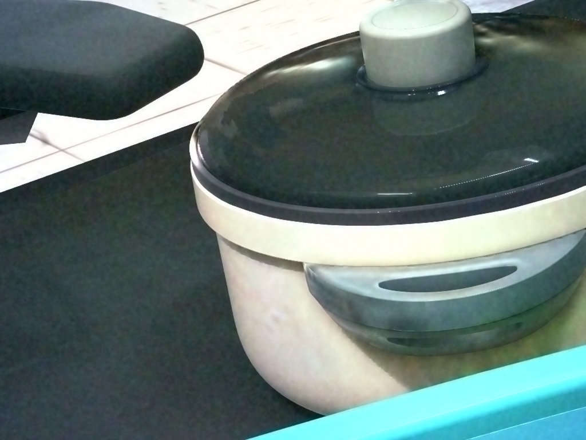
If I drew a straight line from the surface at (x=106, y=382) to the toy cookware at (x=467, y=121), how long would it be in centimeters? 12.5 centimeters.
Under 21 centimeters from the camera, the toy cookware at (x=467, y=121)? Nope.
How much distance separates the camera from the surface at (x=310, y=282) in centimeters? 50.0 centimeters.
